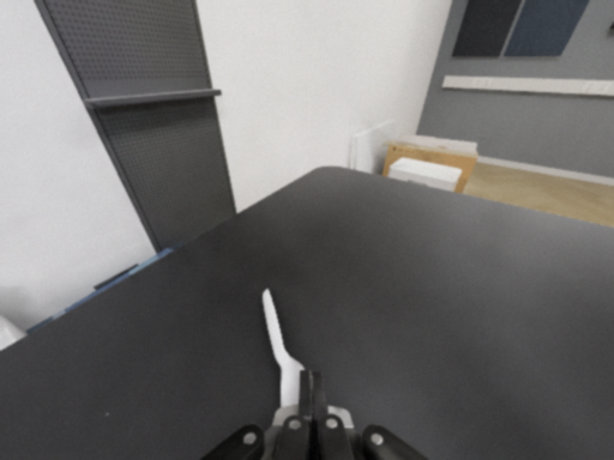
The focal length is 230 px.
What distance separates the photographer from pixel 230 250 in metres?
0.309

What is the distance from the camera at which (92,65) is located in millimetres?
464

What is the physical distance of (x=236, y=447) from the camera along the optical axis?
3.50 inches

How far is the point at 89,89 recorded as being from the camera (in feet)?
1.547

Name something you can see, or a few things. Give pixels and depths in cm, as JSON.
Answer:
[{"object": "white spoon", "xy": [292, 367], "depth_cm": 16.6}]

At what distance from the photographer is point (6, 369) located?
0.186m

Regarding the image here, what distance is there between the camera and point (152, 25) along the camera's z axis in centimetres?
51.9

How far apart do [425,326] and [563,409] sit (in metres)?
0.100

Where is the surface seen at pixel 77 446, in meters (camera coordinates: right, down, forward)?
(-0.150, 0.141, 0.150)

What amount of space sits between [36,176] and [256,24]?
0.710 m

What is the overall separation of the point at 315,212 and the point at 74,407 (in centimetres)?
33.3

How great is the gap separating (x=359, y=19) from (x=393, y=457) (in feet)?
5.229

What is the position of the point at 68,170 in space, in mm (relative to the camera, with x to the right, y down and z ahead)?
(-508, -127, 488)

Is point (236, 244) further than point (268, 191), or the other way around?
point (268, 191)

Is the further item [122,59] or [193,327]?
[122,59]

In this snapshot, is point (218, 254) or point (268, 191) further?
point (268, 191)

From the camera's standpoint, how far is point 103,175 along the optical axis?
539mm

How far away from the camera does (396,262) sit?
0.966 feet
